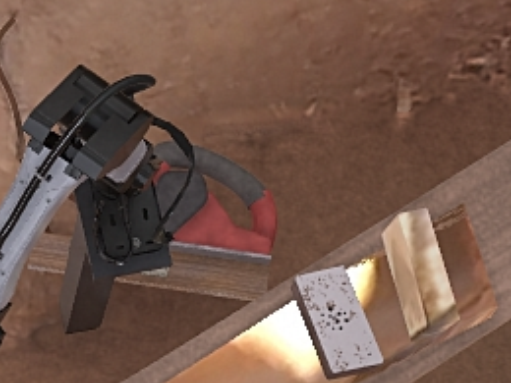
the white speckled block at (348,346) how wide 0.2 feet.
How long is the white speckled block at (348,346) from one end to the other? 0.4 feet.
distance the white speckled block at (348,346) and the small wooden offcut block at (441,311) 0.4 feet.
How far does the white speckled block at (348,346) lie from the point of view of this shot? 8.1 feet.
